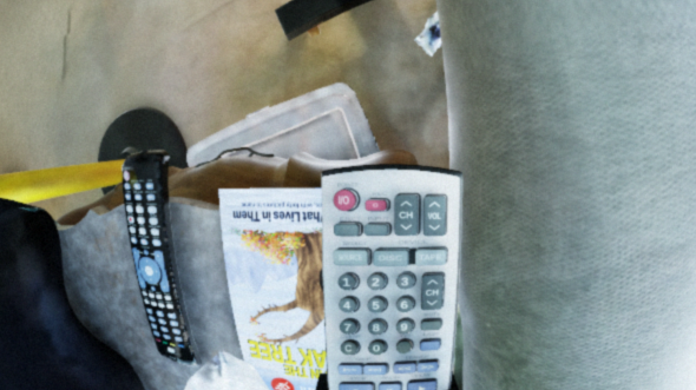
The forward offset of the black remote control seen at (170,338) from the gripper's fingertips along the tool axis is 0.11 m.
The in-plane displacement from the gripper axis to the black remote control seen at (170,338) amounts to 0.20 m left and 0.06 m down.
